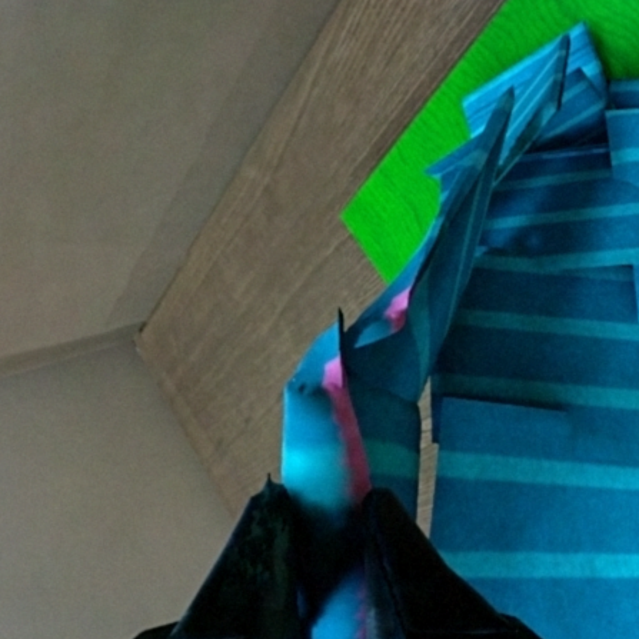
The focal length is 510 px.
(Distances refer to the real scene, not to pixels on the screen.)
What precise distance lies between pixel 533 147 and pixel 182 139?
1.346ft

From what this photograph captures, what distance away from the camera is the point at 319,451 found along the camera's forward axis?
0.234ft

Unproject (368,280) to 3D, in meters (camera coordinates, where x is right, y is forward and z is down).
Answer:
(0.052, 0.550, -0.042)

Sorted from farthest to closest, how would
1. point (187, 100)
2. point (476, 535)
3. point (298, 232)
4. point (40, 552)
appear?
1. point (40, 552)
2. point (298, 232)
3. point (187, 100)
4. point (476, 535)

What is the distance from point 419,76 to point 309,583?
46.4cm

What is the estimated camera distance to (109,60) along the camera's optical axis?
418mm

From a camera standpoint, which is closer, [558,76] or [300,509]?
[300,509]

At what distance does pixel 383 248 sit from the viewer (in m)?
0.431

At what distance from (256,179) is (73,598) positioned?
648mm

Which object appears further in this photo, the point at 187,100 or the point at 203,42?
the point at 187,100

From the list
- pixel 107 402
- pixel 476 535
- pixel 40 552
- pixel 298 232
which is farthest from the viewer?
pixel 107 402

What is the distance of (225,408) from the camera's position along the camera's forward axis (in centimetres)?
83.5

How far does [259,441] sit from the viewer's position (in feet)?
2.580

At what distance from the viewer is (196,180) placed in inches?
25.08

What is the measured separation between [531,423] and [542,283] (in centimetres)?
5.9

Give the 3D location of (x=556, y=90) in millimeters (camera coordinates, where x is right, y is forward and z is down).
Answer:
(70, 149, -67)

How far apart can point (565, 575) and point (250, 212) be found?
22.79 inches

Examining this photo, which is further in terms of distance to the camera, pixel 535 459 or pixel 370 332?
pixel 535 459

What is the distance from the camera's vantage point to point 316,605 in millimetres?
66

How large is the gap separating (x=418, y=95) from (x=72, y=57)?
0.286 m

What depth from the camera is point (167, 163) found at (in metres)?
0.578

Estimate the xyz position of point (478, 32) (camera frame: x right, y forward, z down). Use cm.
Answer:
(12.6, 40.3, -22.8)

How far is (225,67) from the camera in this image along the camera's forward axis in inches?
19.25
